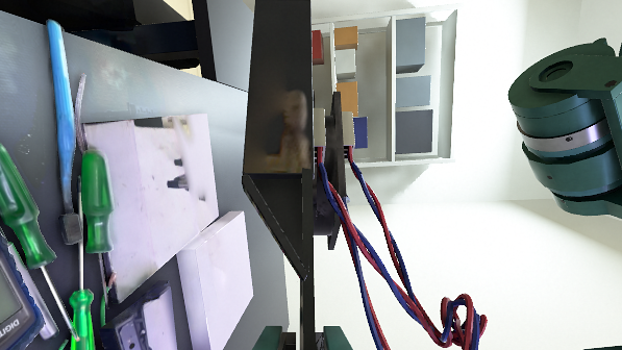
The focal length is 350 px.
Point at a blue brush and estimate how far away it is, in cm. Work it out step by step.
Position in the image: (61, 113)
Edges: (57, 22), (71, 244)
Size in pixels = √((71 − 57)² + (244 − 22)²) = 222 px
True size ≈ 18.2 cm
Distance from the camera = focal length × true size / size in pixels = 350 × 18.2 / 222 = 28.7 cm
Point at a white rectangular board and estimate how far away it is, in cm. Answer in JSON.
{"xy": [171, 176], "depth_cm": 45.8}
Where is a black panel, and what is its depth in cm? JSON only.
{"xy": [274, 192], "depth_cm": 7.5}
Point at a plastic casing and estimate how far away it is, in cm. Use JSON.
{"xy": [124, 336], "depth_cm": 31.9}
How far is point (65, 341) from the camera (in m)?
0.290
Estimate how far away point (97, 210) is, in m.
0.309
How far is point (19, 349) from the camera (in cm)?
20.3
